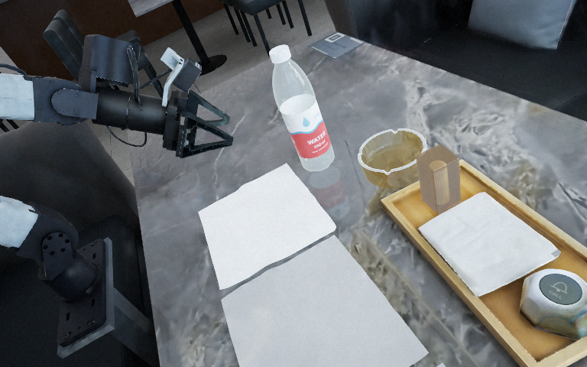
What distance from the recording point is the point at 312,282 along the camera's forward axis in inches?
19.99

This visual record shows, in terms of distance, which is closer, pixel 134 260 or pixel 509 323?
pixel 509 323

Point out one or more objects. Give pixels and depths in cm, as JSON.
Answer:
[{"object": "folded napkin", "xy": [480, 238], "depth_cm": 44.8}, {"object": "translucent rectangular holder", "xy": [442, 187], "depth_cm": 48.6}, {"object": "white sheet", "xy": [251, 214], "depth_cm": 65.1}]

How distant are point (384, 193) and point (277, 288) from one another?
0.730 feet

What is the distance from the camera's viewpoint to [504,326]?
0.38 metres

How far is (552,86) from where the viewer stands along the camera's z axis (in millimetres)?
1101

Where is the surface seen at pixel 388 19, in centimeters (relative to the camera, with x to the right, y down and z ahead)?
(36.7, -63.3, 145.9)

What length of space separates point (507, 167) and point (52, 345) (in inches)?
43.58

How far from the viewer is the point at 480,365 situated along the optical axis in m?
0.37

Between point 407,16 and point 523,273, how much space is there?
135.1cm

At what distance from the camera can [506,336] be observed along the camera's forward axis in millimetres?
368

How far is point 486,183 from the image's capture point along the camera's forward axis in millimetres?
516

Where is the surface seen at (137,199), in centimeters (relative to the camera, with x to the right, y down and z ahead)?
(-33.2, 3.5, 80.7)

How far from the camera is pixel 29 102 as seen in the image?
474mm

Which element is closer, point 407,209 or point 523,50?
point 407,209

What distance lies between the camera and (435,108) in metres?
0.71

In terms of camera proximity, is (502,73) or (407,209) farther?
(502,73)

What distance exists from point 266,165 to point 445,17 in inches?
48.61
